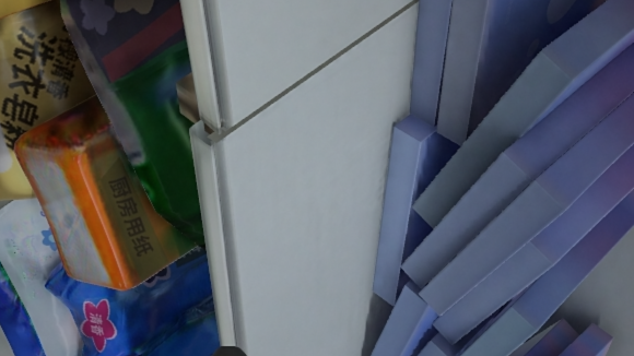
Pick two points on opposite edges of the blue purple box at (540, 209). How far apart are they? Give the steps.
Actual span ≈ 1.9 cm
Endpoints: (522, 190), (551, 222)
Span in the image = √((551 − 522)² + (222 − 190)²) = 43 px
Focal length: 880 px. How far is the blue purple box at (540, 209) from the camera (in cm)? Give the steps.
Distance = focal length × actual span / span in the image = 880 × 1.9 / 43 = 38.9 cm
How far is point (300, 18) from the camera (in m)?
0.373
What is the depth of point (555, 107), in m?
0.424
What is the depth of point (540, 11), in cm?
44.0
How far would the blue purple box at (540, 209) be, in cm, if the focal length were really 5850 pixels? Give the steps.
Distance = focal length × actual span / span in the image = 5850 × 1.9 / 43 = 258.5 cm
